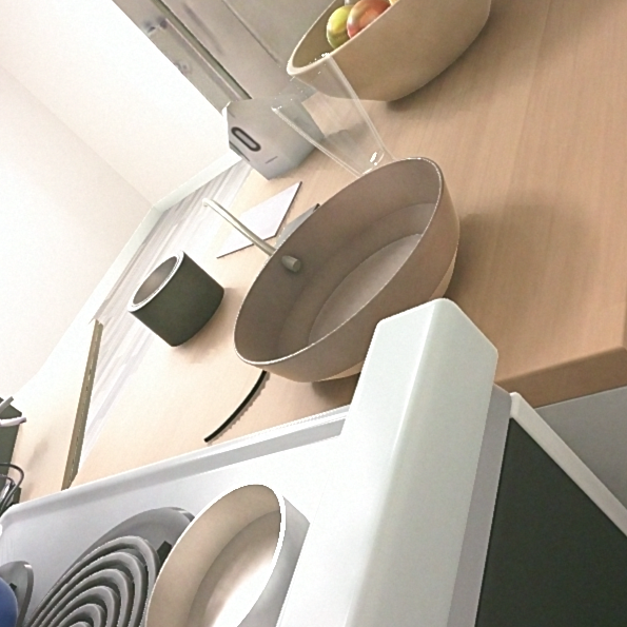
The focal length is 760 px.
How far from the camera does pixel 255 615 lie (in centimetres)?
35.7

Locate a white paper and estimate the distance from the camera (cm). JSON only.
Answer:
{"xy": [265, 215], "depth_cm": 96.6}

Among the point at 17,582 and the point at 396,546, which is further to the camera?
the point at 17,582

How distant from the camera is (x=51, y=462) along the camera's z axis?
1.335 meters

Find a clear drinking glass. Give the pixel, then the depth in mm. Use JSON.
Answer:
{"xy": [331, 124], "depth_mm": 660}

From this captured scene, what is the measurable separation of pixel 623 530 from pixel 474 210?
0.862 ft

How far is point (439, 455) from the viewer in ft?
1.120

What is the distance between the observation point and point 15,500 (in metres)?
1.307

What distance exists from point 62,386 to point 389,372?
4.428 feet

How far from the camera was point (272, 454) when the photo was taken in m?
0.509

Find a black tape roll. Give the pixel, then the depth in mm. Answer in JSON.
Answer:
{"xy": [165, 308], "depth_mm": 839}

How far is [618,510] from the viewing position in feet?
1.534

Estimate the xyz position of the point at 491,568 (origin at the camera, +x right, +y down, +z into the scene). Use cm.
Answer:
(8.4, 12.1, 36.0)

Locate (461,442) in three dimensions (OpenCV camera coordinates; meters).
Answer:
(0.069, 0.060, 0.356)

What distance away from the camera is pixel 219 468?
54.7cm

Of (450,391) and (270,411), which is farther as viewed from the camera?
(270,411)

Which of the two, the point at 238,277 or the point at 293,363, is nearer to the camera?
the point at 293,363

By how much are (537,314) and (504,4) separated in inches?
21.84

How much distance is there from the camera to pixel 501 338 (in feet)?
1.548

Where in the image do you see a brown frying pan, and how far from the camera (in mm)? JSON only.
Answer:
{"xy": [411, 243], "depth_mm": 629}

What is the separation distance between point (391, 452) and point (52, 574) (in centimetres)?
41.3
